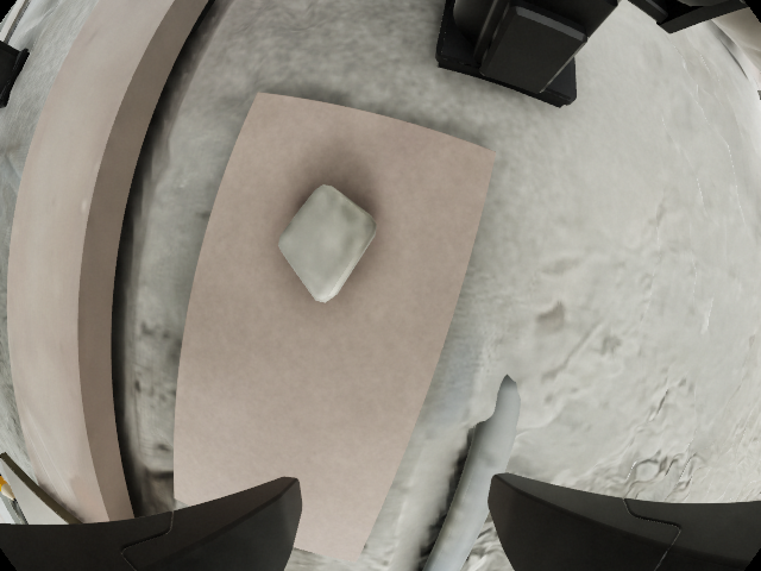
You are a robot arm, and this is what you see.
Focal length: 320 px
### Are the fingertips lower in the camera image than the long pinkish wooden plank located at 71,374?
yes

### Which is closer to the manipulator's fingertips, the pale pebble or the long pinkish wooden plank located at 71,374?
pale pebble

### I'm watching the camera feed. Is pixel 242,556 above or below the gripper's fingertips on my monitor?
below

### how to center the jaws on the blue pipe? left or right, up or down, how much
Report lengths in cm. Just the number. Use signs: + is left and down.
(-3.1, 6.4)

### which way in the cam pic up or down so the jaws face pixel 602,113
up

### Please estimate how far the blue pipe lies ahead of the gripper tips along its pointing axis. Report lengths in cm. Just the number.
4.7

